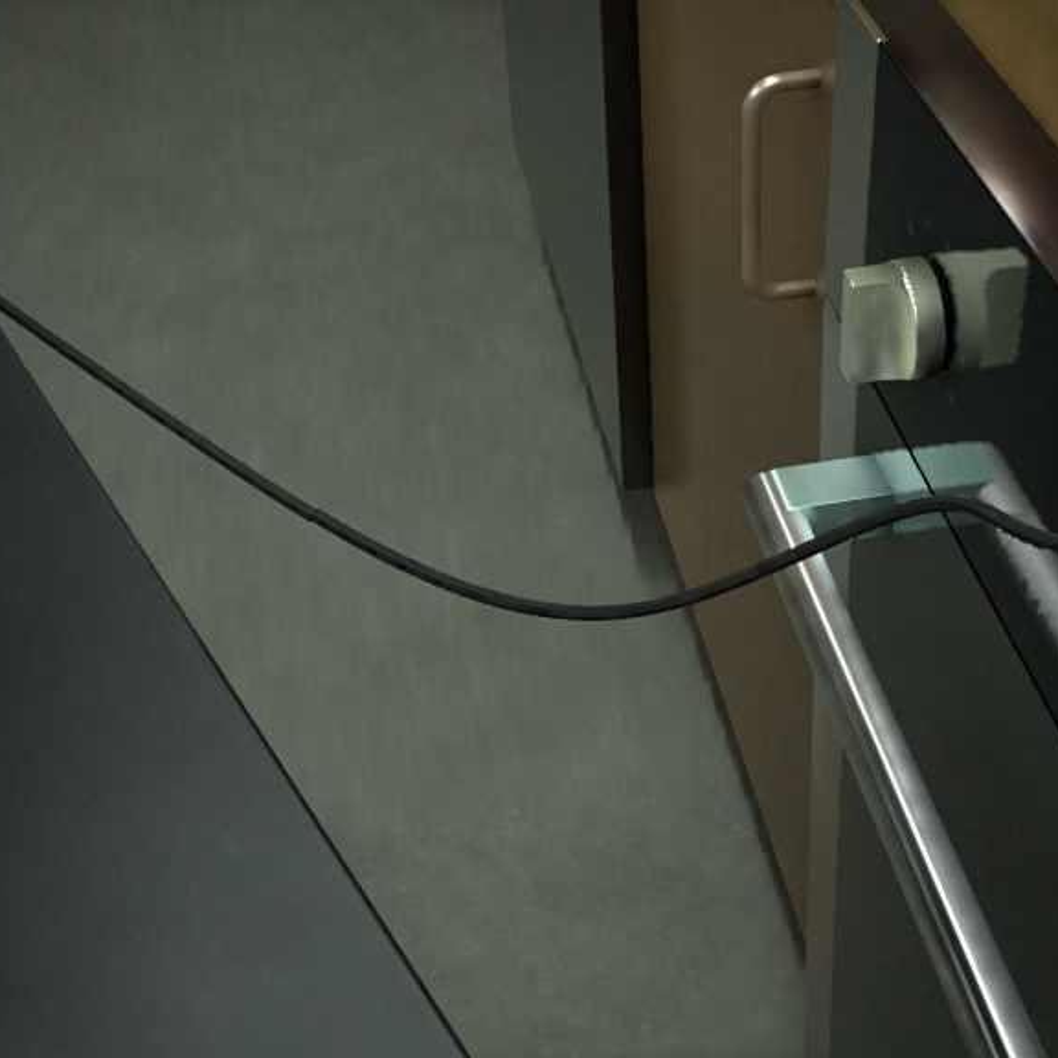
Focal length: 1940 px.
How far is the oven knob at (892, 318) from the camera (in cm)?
60.3
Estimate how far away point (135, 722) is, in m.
0.38
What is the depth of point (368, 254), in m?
2.01
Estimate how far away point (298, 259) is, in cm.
200.9
